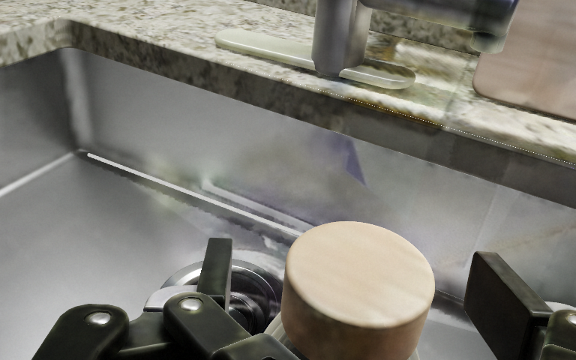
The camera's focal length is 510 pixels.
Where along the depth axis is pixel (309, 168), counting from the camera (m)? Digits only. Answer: 0.482
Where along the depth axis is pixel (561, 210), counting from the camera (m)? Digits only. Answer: 0.385
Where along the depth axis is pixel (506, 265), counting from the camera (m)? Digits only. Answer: 0.153
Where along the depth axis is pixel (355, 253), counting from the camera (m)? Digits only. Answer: 0.164
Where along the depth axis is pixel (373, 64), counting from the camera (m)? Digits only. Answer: 0.440
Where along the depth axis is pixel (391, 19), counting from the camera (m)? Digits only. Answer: 0.545
